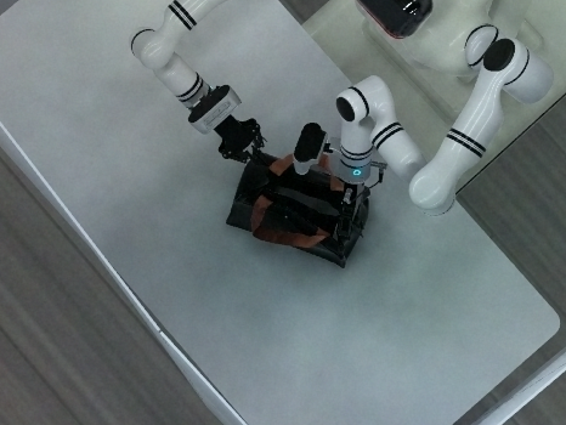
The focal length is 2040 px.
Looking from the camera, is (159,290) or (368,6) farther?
(159,290)

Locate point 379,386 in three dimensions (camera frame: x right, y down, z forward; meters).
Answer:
(0.185, 0.334, 3.920)

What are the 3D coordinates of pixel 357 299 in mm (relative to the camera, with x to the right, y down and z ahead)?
(144, 168, 3945)

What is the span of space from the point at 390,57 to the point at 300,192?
74.2 cm

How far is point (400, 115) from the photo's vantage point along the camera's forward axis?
4434 millimetres

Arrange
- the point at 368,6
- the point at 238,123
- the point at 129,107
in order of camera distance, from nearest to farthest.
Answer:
the point at 368,6 → the point at 238,123 → the point at 129,107

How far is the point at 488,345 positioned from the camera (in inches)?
154.72

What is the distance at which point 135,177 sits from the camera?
3983 mm

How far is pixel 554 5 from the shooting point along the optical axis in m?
4.468

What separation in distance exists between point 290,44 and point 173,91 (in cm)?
42.5

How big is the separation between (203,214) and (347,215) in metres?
0.394

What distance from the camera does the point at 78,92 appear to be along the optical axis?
4.008m

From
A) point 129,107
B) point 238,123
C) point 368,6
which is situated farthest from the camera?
point 129,107

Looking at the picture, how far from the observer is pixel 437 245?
12.988ft

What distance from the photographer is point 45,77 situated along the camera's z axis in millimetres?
4013

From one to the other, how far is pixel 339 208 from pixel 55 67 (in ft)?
2.152

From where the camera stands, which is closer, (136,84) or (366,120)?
(366,120)

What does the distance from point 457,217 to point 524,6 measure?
449 mm

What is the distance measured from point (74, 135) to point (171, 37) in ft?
1.588

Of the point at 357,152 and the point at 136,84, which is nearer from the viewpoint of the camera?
the point at 357,152

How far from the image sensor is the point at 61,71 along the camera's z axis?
13.171 ft

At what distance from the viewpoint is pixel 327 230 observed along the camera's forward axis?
3795 mm

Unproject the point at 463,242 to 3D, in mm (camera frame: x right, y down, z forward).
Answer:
(350, 58, 3959)
